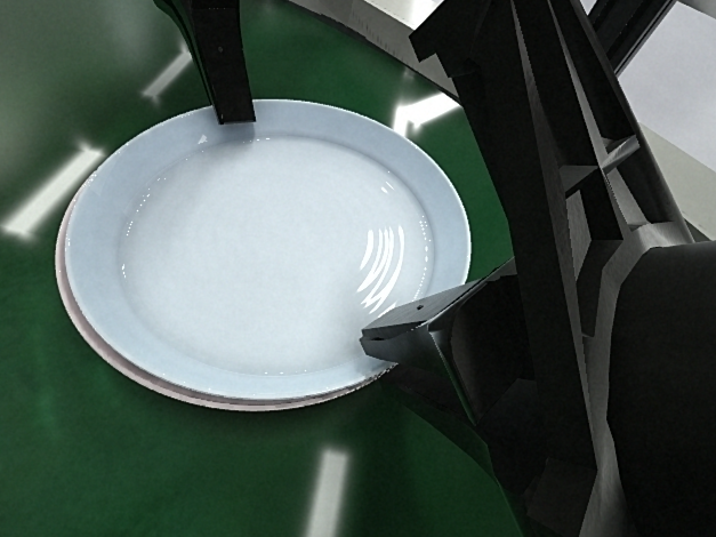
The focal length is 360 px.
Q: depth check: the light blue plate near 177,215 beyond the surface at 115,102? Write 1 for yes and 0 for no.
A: 0
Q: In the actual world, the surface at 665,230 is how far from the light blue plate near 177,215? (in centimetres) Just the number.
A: 18.8
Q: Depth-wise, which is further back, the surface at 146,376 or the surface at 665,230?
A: surface at 146,376
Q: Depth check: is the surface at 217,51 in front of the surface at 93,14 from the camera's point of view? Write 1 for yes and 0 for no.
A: 1
